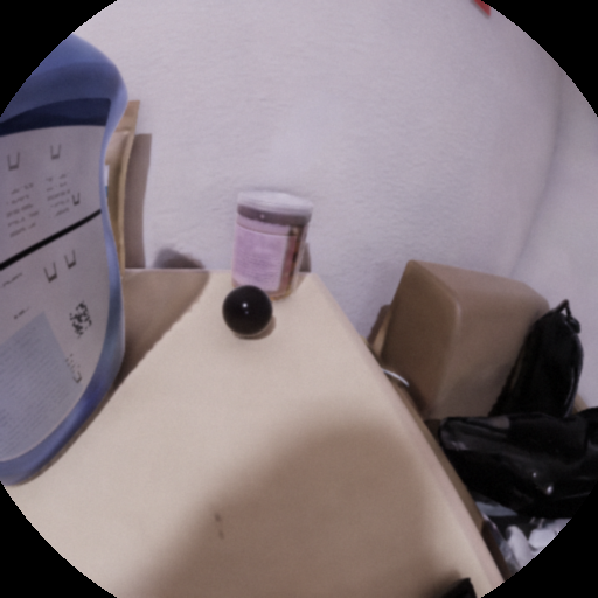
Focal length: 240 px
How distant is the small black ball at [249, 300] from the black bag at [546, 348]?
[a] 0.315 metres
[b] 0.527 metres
[b]
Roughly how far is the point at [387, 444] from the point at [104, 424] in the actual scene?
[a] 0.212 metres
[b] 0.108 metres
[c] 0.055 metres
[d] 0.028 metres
[a]
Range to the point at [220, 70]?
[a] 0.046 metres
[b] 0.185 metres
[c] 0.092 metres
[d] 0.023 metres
[b]
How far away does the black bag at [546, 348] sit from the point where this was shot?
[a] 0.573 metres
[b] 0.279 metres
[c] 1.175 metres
[b]
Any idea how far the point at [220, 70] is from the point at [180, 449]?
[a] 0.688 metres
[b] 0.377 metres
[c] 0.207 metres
[b]
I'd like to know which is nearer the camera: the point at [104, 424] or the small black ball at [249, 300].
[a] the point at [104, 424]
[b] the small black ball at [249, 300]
[a]
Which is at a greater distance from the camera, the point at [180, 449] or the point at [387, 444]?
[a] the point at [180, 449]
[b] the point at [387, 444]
[b]
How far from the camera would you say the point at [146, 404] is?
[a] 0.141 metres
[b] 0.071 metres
[a]
